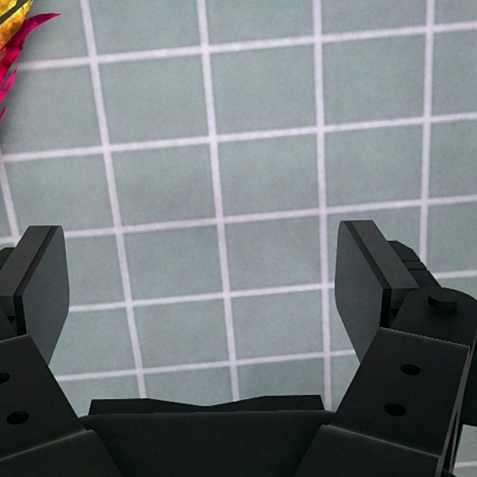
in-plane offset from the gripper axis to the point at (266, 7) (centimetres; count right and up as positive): [2.8, 4.6]
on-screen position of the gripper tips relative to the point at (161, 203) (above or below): below
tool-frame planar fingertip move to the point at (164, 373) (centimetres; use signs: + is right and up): [-1.8, -12.8]
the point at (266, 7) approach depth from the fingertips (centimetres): 15.0
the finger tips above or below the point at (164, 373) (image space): above
